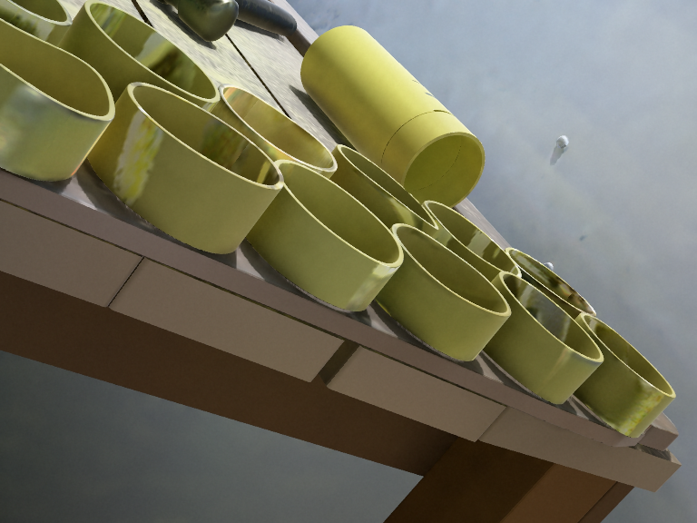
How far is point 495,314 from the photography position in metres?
0.351

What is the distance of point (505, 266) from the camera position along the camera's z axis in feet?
1.500

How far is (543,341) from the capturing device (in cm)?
37.8

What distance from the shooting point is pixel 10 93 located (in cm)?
23.8

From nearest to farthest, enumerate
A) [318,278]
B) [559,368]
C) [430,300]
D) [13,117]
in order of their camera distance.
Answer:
1. [13,117]
2. [318,278]
3. [430,300]
4. [559,368]

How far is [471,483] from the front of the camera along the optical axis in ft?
1.616

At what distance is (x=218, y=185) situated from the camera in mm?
276

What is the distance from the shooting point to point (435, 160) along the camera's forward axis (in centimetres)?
59.0

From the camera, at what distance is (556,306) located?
1.391ft

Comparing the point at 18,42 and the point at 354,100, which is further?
the point at 354,100

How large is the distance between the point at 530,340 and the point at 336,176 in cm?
9.3

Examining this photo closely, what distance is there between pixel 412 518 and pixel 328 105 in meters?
0.236

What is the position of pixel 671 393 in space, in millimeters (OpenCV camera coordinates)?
(133, 55, 434)

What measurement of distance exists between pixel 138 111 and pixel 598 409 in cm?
23.2

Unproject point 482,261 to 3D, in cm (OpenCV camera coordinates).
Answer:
(5.4, 0.0, 42.0)

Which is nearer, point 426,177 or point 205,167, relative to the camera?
point 205,167

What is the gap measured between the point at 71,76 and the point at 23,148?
0.047m
